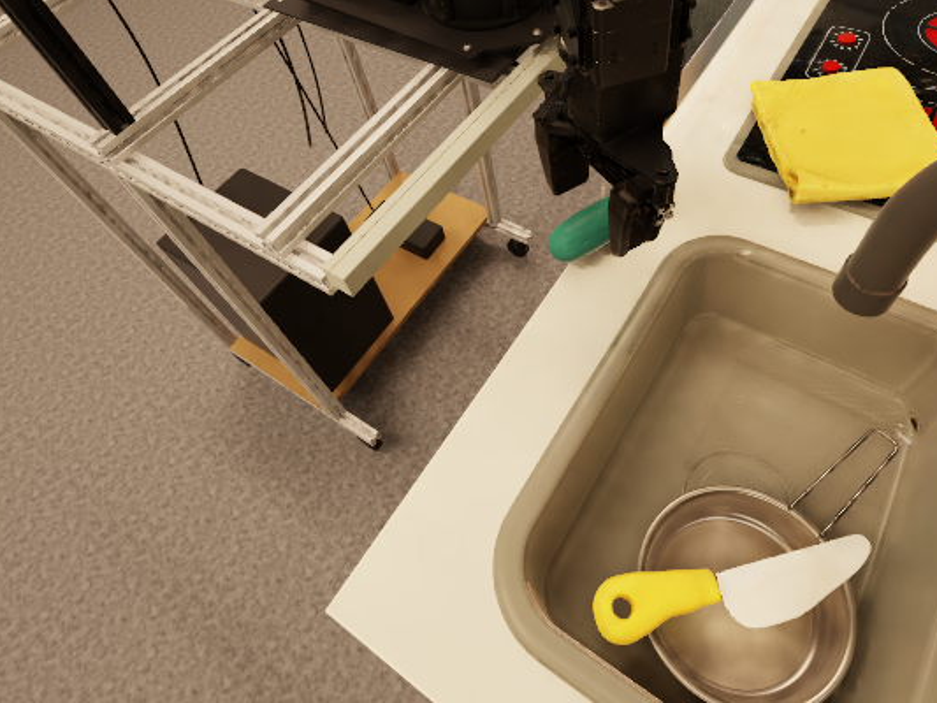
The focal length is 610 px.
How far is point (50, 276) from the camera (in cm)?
127.9
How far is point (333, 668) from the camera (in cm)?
81.9
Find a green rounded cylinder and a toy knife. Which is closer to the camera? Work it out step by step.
Green rounded cylinder: at (581, 225), depth ≈ 35.0 cm
Toy knife: at (651, 600), depth ≈ 27.8 cm
Comparison: 27.8 < 35.0
Closer: toy knife
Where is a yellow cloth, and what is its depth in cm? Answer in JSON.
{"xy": [846, 136], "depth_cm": 38.6}
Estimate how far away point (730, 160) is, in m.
0.394
